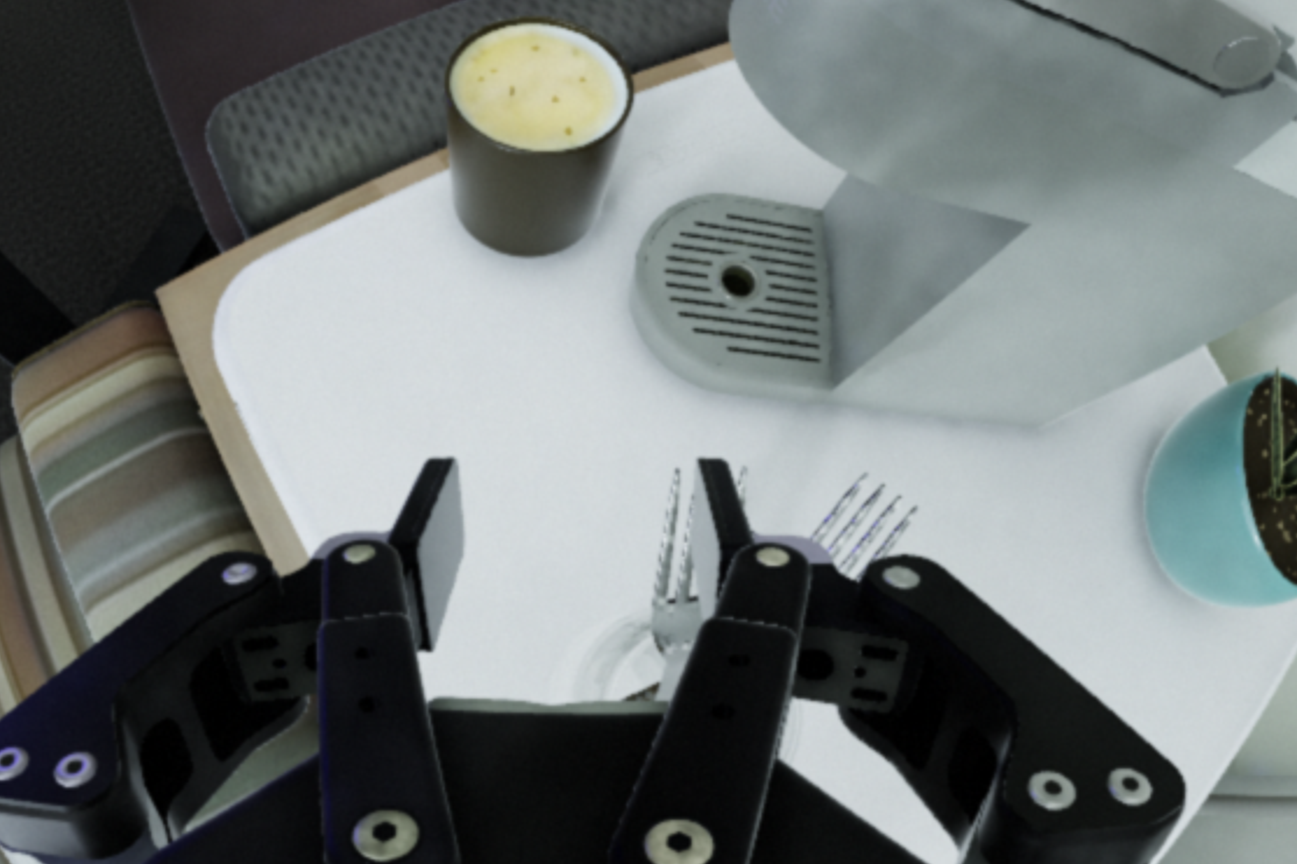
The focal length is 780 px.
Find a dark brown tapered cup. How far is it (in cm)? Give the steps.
Location: (529, 166)
Opposite edges: (447, 137), (621, 137)
Size in the image = 621 - 447 = 174 px
Actual size ≈ 8.0 cm
Distance = focal length × actual size / size in the image = 780 × 8.0 / 174 = 35.9 cm
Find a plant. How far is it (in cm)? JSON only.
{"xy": [1279, 534], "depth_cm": 33.7}
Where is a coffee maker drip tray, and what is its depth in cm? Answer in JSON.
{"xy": [657, 331], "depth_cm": 38.3}
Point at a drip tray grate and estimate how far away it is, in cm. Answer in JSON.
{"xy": [736, 280], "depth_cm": 41.1}
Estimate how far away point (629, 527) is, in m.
0.376
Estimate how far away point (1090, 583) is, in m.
0.405
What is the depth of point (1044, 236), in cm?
23.5
